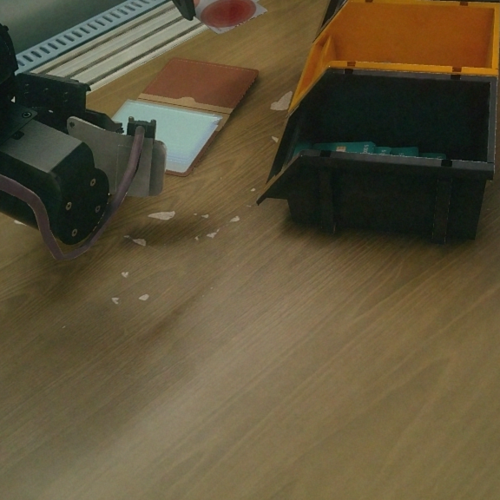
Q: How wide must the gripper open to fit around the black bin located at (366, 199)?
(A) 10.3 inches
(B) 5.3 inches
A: (B)
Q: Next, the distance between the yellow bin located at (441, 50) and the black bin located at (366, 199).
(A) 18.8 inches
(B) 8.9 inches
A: (B)
